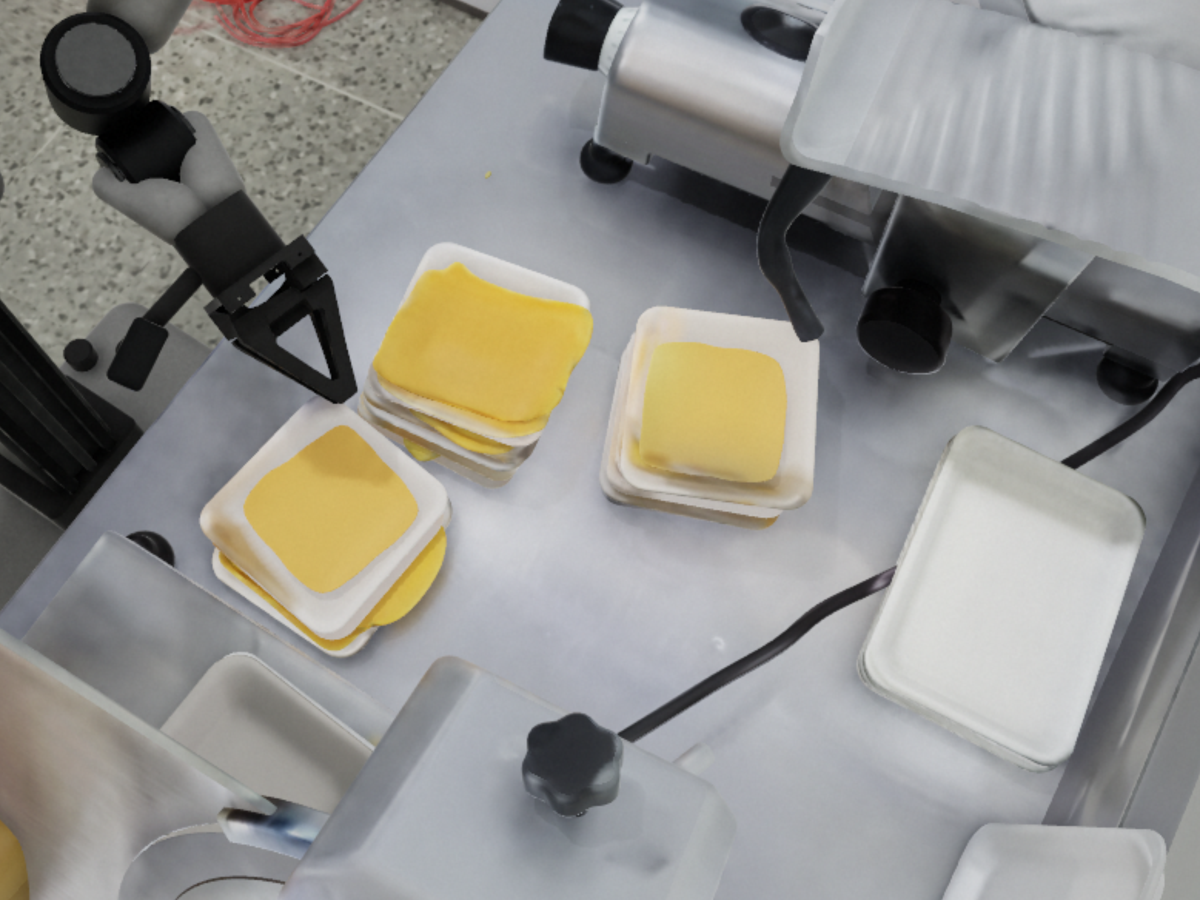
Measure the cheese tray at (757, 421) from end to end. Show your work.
Real size: about 12.7 cm
Opposite edges: (628, 396), (816, 419)
Size in the image = sqrt((816 - 628)^2 + (419 - 396)^2) = 189 px
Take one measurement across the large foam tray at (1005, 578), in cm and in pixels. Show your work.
Real size: about 14.0 cm
Opposite edges: (907, 551), (1110, 636)
Size in the image = sqrt((1110 - 907)^2 + (636 - 551)^2) = 220 px
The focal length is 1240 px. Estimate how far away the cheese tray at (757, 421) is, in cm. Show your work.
Depth = focal length * real size / size in the image = 1240 * 12.7 / 189 = 83.3 cm
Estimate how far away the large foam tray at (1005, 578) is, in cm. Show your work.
Depth = focal length * real size / size in the image = 1240 * 14.0 / 220 = 78.9 cm
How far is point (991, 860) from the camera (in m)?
0.786
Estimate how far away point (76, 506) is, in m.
1.566
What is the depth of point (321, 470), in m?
0.871
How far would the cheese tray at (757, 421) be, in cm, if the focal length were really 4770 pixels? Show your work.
Depth = focal length * real size / size in the image = 4770 * 12.7 / 189 = 320.5 cm
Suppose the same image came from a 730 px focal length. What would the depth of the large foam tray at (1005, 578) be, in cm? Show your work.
Depth = focal length * real size / size in the image = 730 * 14.0 / 220 = 46.5 cm
